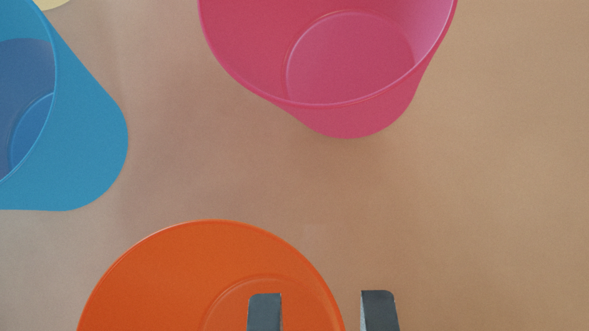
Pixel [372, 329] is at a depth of 6 in.
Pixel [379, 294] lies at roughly 7 in from the camera.
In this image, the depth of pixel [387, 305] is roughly 6 in.
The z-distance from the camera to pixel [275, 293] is 7 in.
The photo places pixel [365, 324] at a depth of 6 in.
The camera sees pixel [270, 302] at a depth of 7 in.
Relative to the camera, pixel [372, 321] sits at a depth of 6 in.
